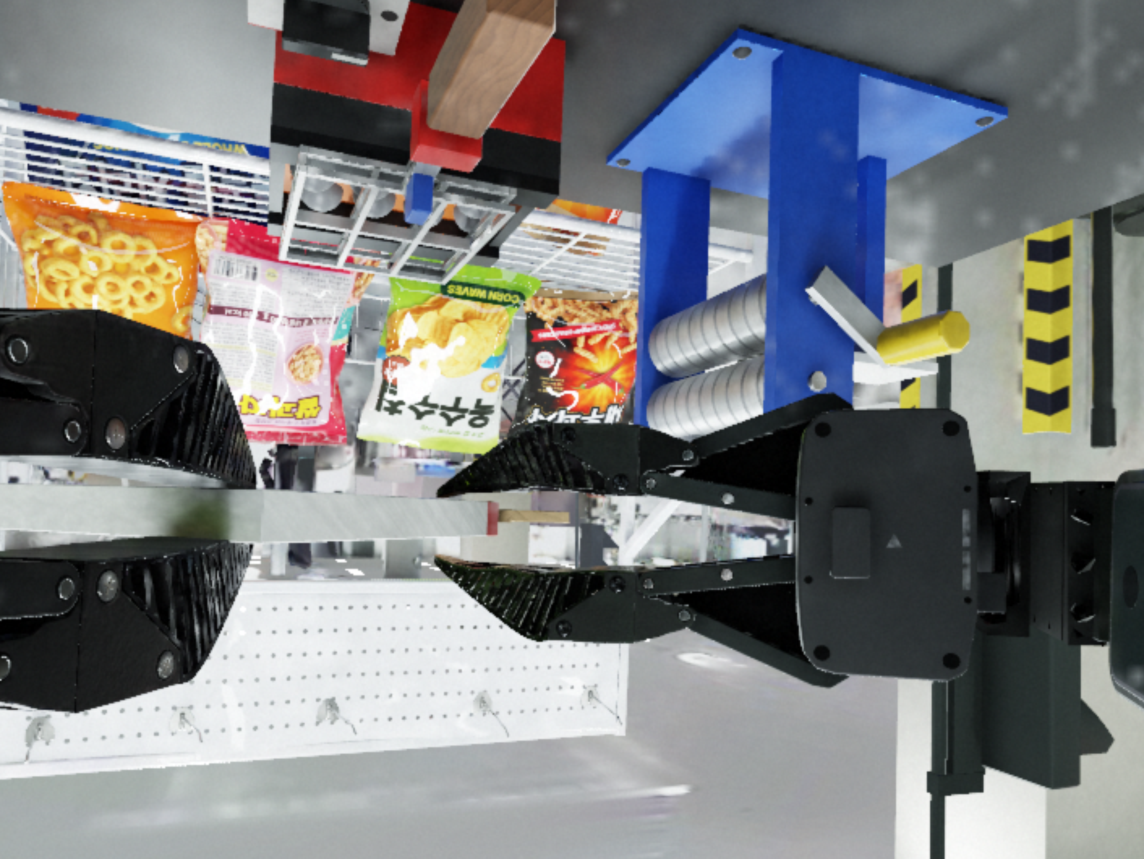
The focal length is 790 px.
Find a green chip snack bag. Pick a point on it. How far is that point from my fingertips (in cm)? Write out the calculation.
Where the fingertips would meet: pixel (238, 511), depth ≈ 20.2 cm
Green chip snack bag: pixel (457, 324), depth ≈ 83.1 cm
Forward = object depth - fingertip depth = 83.1 - 20.2 = 62.9 cm
Right of the fingertips ≈ -0.5 cm
Down from the fingertips ≈ -17.5 cm
Straight-line distance = sqrt(forward^2 + right^2 + down^2) = sqrt(62.9^2 + (-0.5)^2 + (-17.5)^2) = 65.3 cm
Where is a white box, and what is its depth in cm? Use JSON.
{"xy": [297, 522], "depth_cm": 18.2}
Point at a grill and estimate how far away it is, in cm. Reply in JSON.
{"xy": [495, 25], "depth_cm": 25.5}
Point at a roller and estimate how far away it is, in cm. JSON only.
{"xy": [802, 313], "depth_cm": 42.7}
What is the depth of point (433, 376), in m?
0.86
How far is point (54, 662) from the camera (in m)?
0.12
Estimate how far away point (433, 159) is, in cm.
34.1
